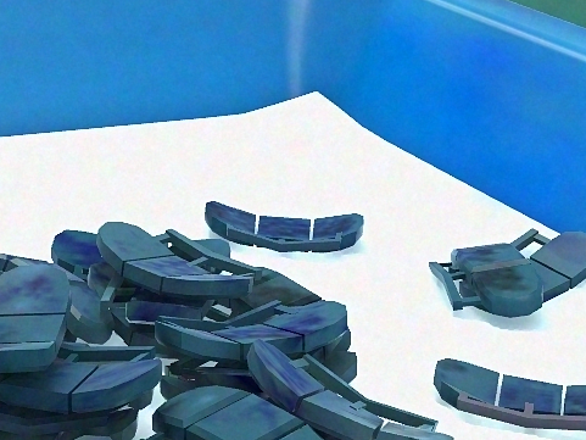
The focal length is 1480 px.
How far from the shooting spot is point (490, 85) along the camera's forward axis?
11.98 inches

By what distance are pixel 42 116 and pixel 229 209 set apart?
0.057 meters

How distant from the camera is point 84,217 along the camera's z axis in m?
0.274

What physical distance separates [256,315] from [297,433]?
3.6 centimetres

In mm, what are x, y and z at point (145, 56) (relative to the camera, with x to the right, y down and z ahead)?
(-32, -36, 322)

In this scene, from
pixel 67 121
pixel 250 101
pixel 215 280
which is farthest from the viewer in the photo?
pixel 250 101

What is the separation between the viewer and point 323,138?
1.062ft

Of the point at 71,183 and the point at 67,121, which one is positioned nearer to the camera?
the point at 71,183

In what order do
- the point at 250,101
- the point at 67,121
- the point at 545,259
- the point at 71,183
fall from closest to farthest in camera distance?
the point at 545,259 → the point at 71,183 → the point at 67,121 → the point at 250,101

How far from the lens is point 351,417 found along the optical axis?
0.633 feet

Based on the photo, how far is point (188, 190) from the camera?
0.958 ft

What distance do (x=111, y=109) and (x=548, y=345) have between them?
4.75 inches

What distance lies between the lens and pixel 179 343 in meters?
0.199

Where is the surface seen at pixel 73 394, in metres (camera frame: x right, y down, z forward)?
(-0.028, 0.022, 0.185)

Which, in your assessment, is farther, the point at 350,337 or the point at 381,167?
the point at 381,167

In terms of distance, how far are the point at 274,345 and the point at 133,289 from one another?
35 mm

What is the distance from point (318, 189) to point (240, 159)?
0.071 feet

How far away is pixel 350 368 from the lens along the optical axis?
21.4 cm

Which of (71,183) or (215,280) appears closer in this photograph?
(215,280)

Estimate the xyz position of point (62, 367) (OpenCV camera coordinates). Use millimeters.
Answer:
(-31, 20, 196)

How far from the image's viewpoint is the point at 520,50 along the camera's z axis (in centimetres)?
30.0

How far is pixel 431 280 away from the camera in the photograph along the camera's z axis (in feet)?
0.854

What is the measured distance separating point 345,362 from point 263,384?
0.024 metres
